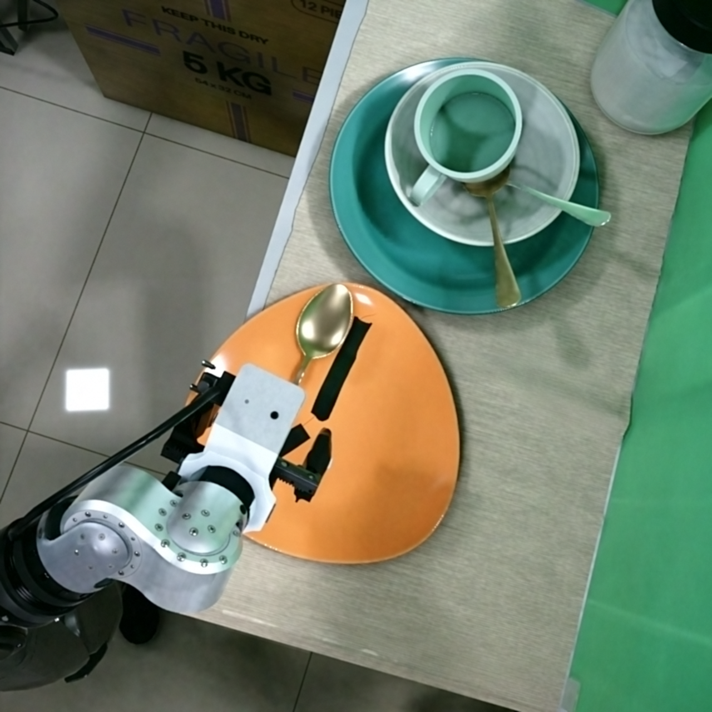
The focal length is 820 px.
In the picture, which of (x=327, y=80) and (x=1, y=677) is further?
(x=1, y=677)

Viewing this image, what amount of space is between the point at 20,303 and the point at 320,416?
967mm

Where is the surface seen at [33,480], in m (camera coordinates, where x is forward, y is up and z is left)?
(1.440, -0.217, 0.565)

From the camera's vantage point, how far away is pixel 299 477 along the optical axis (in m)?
0.574

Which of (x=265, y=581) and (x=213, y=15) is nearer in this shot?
(x=265, y=581)

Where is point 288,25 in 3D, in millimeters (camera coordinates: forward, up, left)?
(1135, 456, 92)

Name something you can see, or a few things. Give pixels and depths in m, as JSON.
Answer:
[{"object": "light green mug", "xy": [473, 134], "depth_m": 0.747}, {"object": "gold utensil", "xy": [503, 275], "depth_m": 0.670}, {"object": "gold spoon", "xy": [321, 316], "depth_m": 0.743}]

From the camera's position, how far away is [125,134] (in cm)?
156.1

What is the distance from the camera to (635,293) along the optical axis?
0.774m

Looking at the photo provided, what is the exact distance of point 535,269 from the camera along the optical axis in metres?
0.748

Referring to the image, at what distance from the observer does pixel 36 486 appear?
1439 mm

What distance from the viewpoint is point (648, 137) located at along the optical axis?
0.807 meters

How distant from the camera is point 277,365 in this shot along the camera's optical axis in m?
0.739

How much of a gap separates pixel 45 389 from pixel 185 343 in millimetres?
259

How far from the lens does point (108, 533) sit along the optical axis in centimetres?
46.5

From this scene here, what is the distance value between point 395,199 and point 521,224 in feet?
0.397

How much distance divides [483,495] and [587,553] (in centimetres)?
10.4

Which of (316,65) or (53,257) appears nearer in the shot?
(316,65)
